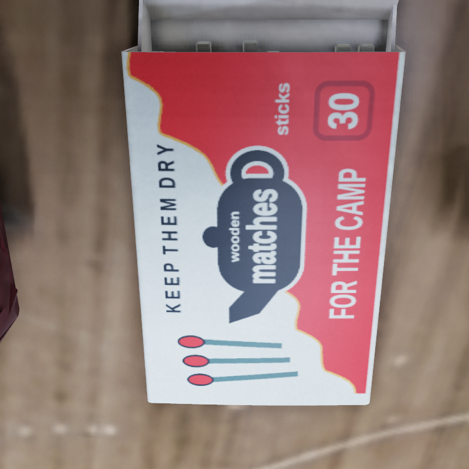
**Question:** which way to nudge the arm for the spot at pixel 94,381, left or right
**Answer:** left

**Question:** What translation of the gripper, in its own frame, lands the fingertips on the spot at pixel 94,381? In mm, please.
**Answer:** left by 28 millimeters / down by 35 millimeters / forward by 16 millimeters

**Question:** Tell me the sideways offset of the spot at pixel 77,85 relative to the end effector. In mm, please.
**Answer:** left by 25 millimeters

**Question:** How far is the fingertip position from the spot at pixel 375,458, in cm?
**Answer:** 6.0 centimeters

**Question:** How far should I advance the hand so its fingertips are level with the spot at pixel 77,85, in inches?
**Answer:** 0.6 inches

